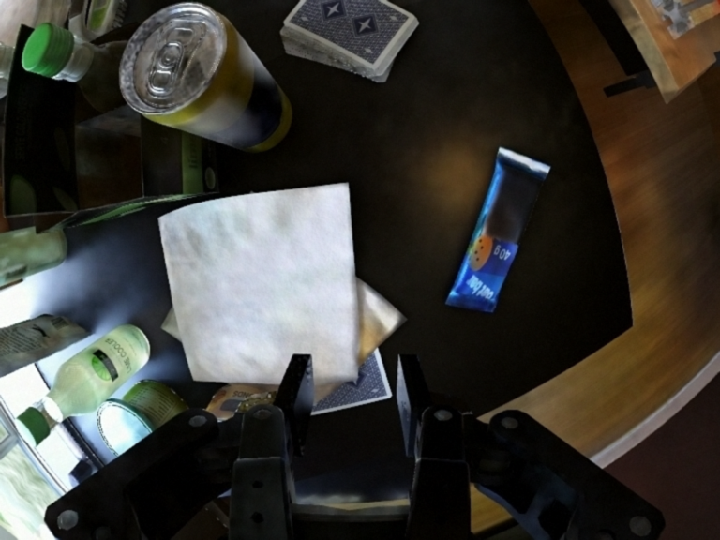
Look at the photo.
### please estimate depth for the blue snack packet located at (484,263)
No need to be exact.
~26 centimeters.

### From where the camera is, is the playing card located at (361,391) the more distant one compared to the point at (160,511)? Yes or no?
Yes.

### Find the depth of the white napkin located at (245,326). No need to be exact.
~28 centimeters.

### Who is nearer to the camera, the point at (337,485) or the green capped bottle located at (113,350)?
The green capped bottle located at (113,350).

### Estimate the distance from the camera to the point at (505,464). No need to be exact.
~8 centimeters.

